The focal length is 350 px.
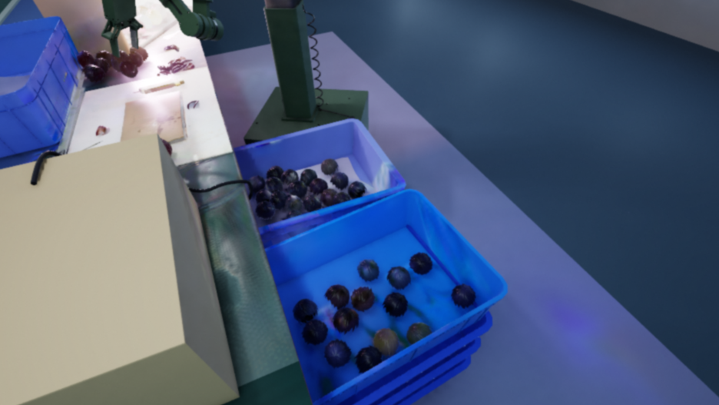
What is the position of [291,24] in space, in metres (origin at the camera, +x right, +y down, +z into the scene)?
(-0.295, -0.772, 1.519)

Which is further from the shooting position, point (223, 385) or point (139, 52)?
point (139, 52)

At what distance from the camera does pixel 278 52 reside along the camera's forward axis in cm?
161.8

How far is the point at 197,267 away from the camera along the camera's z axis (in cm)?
59.2

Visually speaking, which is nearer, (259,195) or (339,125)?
(259,195)

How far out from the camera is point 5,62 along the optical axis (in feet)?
4.368

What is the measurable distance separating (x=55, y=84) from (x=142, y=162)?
2.654 ft

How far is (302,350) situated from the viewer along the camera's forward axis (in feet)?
3.020

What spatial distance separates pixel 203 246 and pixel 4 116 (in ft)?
2.437

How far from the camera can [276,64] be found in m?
1.661

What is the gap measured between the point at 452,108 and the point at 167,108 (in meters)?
1.926

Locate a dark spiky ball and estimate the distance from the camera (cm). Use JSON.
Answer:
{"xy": [336, 356], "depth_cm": 84.5}

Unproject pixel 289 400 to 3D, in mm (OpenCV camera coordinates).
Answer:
(-109, 305, 537)

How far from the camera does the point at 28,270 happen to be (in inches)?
18.32

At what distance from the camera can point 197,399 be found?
0.491 metres

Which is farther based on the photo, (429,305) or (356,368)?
(429,305)

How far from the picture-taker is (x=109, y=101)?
1187mm

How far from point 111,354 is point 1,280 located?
0.729 ft
